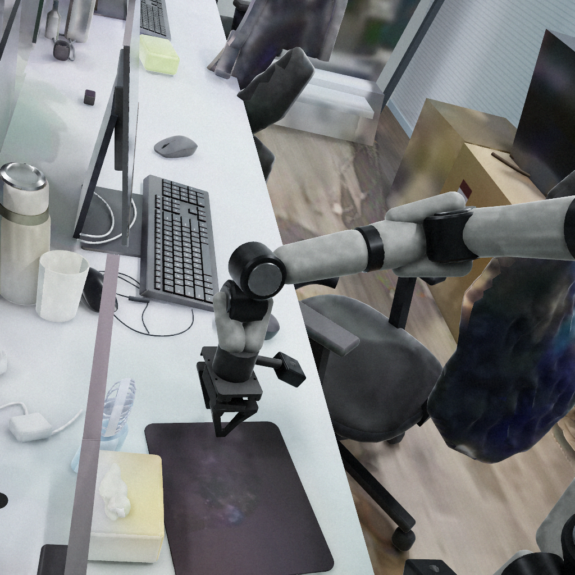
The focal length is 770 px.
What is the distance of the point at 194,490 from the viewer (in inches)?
40.38

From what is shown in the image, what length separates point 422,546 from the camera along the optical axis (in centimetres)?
212.2

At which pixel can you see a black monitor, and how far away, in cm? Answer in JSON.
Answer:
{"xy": [112, 210], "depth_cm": 153.4}

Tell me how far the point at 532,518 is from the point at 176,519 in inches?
66.40

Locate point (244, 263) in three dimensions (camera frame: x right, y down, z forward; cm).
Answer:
(-5.5, -3.1, 98.4)

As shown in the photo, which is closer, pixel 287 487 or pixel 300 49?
pixel 287 487

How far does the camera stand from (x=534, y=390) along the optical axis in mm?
1627

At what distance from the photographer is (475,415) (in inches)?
64.47

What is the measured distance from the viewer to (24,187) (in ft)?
3.737

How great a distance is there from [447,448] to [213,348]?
1.586m

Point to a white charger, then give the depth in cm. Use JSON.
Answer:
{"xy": [22, 427], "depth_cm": 100.3}

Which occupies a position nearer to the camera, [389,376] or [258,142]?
[389,376]

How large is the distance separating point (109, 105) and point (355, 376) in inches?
33.38

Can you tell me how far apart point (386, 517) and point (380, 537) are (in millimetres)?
80

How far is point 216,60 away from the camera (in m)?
2.390

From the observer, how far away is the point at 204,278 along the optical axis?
141.9cm

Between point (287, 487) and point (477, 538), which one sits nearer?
point (287, 487)

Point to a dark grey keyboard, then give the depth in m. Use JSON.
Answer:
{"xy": [183, 237], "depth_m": 1.508}

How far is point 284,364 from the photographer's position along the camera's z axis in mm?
1100

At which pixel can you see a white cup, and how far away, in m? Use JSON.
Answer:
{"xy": [58, 292], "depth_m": 1.182}

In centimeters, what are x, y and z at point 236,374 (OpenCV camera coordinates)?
(-6.9, 11.8, 105.3)
